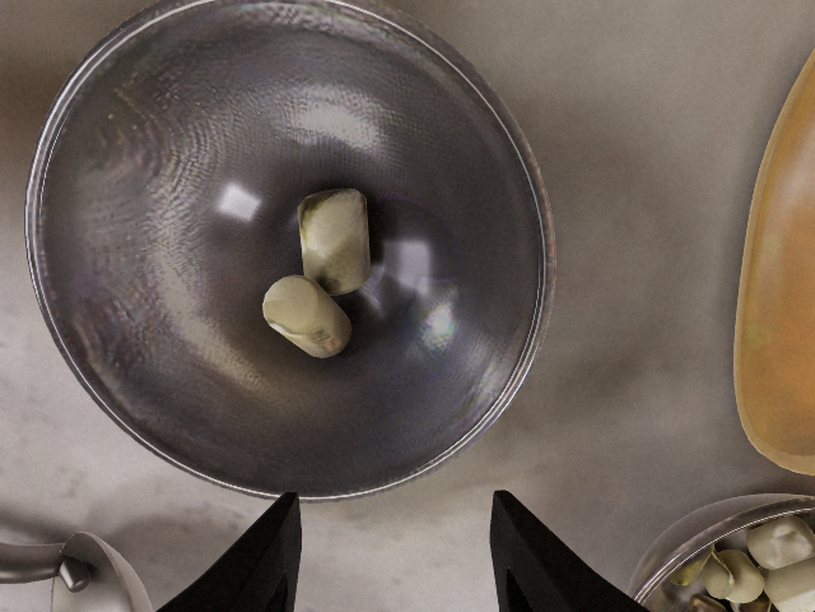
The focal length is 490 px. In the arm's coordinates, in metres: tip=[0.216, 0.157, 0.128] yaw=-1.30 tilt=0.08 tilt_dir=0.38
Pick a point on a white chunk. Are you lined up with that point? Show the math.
White chunk: pixel (769, 552)
Where the gripper would land: (396, 358)
Gap right in the picture ≈ 0.174 m
Gap up in the picture ≈ -0.100 m
Picture right, in the arm's axes = (cos(yaw), sin(yaw)) = (cos(-1.30), sin(-1.30)) = (0.267, -0.964)
Picture up, in the arm's axes = (-sin(yaw), cos(yaw)) = (0.964, 0.267)
Move = gap right × picture right + gap up × picture up = 0.174 × (0.267, -0.964) + (-0.100) × (0.964, 0.267) = (-0.050, -0.194) m
Target = tip + move = (0.216, 0.157) + (-0.050, -0.194) = (0.166, -0.037) m
Distance to move = √((-0.050)² + (-0.194)²) = 0.200 m
Lined up (within 0.02 m)? 0.200 ≥ 0.02, so no
